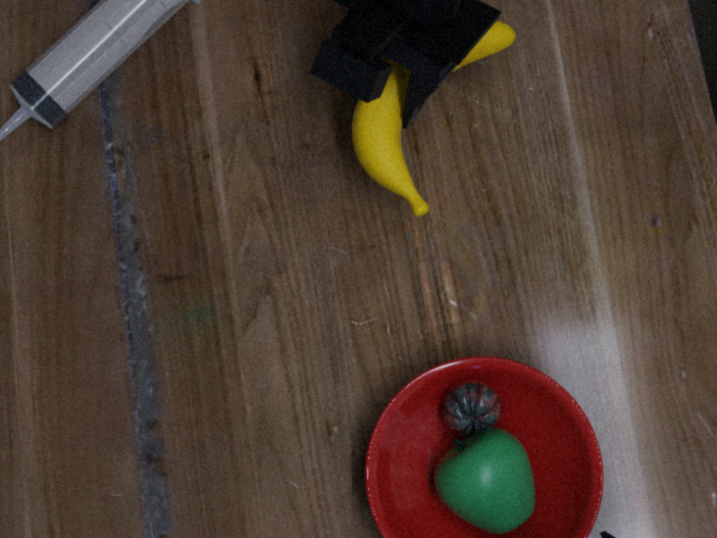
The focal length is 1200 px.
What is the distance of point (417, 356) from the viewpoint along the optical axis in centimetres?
91.1

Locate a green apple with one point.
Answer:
[474,471]

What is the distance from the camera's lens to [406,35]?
790mm

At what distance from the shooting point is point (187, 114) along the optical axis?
0.97 metres

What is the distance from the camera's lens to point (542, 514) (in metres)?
0.85

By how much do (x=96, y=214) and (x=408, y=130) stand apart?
257mm

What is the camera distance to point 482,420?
2.768ft

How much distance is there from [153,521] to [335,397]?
16.3 centimetres

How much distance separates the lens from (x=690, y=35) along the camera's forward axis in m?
0.96

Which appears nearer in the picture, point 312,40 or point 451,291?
point 451,291

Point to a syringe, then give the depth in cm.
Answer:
(115, 36), 94.4 cm

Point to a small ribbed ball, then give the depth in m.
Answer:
(480, 413), 0.841 m

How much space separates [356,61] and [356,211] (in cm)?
22.0

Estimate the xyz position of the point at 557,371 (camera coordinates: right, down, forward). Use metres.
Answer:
(0.149, 0.076, 0.901)

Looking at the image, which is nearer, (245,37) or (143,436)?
(143,436)

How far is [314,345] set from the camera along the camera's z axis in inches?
36.15

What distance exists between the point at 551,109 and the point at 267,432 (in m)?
0.34

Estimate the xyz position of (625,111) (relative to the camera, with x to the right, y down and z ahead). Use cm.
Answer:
(21.0, -12.4, 94.8)

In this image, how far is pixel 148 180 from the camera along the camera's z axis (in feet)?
3.15
